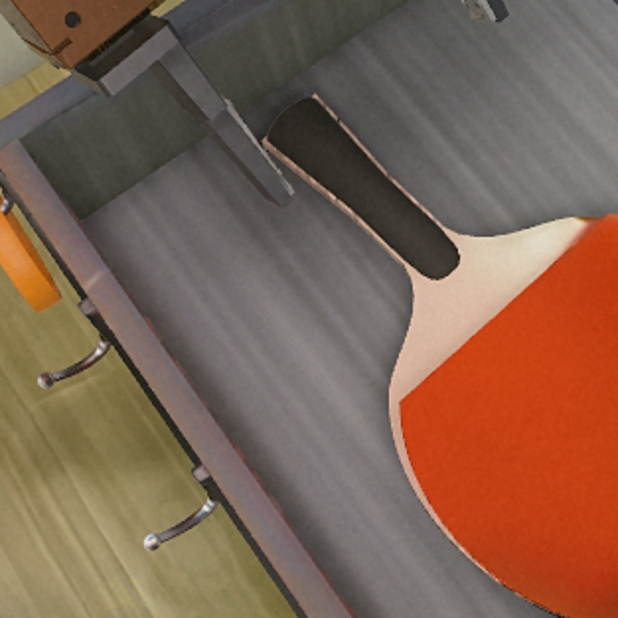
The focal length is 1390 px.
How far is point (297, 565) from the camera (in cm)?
45.4
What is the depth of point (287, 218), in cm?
58.5
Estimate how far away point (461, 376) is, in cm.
53.5
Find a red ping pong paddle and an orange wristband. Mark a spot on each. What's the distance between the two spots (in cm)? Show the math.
Red ping pong paddle: pixel (579, 427), depth ≈ 52.4 cm
Orange wristband: pixel (16, 255), depth ≈ 57.1 cm
Difference across the image ≈ 23.5 cm
Depth difference = 57.1 − 52.4 = 4.7 cm
Distance = √(difference across the image² + depth difference²) = √(23.5² + 4.7²) = 24.0 cm
